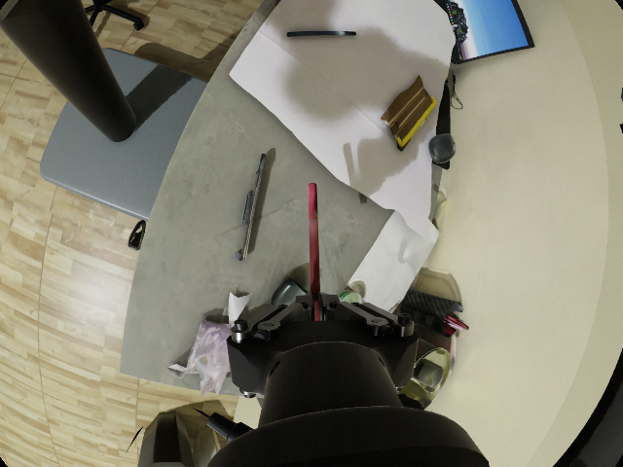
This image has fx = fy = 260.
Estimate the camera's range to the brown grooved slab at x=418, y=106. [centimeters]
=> 46.1
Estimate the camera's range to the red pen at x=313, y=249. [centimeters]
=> 23.3
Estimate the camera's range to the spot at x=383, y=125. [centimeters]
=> 43.2
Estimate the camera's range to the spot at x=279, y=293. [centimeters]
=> 35.2
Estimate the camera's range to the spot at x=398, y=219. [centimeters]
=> 46.4
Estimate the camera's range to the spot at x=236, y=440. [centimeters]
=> 3.9
